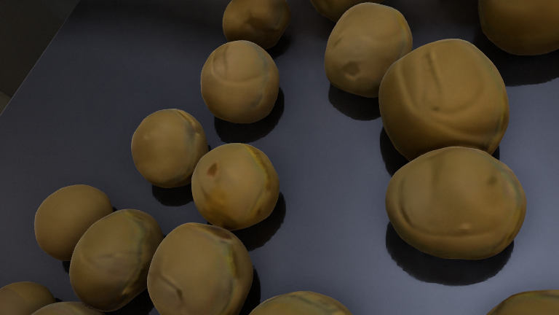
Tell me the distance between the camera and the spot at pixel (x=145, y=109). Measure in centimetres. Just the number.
21.2
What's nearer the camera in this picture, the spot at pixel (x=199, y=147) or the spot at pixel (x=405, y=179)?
spot at pixel (x=405, y=179)
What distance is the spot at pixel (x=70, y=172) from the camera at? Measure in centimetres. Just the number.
20.9
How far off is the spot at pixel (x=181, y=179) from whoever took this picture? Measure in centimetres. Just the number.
16.0
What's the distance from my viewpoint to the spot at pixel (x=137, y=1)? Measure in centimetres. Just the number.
27.0
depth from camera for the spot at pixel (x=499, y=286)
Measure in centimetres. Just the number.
11.5
